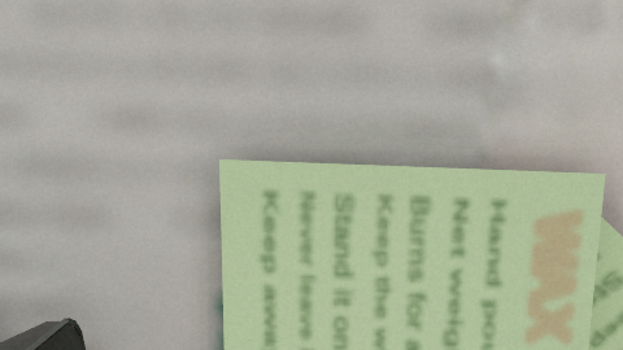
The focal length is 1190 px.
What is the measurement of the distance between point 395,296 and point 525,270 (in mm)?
11

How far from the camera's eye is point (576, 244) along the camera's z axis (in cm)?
9.9

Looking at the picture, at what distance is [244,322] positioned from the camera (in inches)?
4.09

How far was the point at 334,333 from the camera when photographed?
104 mm

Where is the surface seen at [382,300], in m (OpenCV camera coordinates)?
(0.006, 0.011, 0.102)

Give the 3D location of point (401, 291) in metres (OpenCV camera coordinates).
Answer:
(0.008, 0.010, 0.102)

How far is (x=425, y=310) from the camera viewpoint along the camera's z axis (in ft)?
0.335

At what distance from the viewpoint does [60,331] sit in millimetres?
75

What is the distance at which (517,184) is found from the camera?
98 mm

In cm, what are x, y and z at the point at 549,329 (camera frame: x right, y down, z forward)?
(2.1, 1.3, 10.2)

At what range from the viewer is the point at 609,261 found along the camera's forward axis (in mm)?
102

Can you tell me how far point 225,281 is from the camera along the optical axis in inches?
4.06

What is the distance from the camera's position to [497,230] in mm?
99
